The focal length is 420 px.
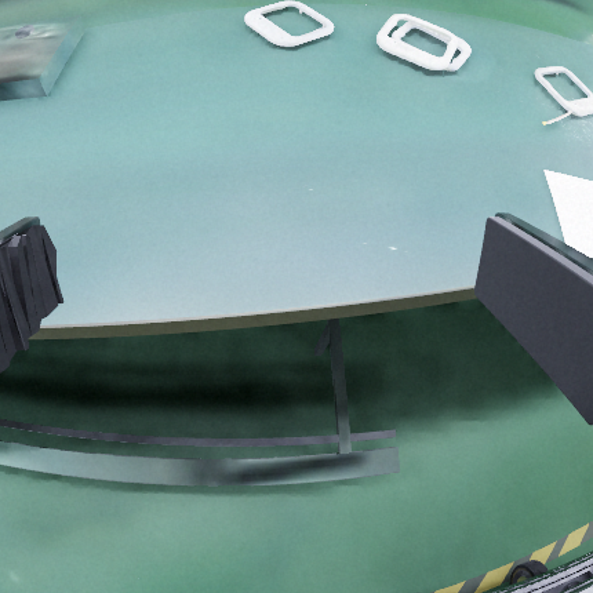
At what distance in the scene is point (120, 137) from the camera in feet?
1.15

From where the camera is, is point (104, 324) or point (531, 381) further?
point (531, 381)

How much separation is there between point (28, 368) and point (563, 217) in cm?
122.1

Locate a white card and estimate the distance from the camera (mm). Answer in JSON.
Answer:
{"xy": [578, 207], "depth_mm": 363}

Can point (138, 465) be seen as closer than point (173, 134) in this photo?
No

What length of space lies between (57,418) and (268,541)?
2.036ft

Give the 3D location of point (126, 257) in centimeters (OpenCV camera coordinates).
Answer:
(-13.1, -2.9, 30.3)

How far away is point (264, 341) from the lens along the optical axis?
1.09 m

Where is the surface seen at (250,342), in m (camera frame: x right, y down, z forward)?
(-0.119, 0.121, 1.089)

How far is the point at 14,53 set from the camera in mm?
360

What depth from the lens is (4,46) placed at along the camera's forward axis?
1.199 ft

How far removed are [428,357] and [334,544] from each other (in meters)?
0.55

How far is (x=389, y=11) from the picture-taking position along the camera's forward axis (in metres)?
0.48

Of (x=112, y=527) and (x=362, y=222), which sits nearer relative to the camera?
(x=362, y=222)

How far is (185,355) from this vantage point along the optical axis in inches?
41.70

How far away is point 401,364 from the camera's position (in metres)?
1.10

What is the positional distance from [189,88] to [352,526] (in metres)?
0.99

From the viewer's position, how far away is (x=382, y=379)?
3.548 feet
